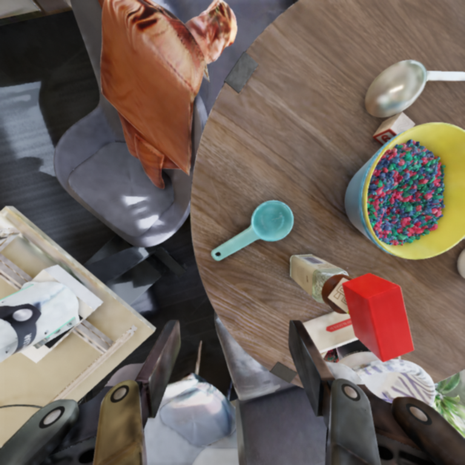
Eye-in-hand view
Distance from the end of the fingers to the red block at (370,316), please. Roughly 10.8cm
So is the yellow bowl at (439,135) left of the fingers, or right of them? Right
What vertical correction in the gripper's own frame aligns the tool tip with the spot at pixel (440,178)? Up by 12.3cm
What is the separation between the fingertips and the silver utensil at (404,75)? Roughly 36.9cm
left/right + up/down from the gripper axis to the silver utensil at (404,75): Right by 22.6cm, then up by 25.3cm
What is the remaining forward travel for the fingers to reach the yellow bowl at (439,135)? Roughly 13.1cm
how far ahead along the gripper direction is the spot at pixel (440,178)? Roughly 15.4cm
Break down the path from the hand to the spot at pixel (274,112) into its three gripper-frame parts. Right by 6.5cm, then up by 22.7cm, then forward by 18.1cm
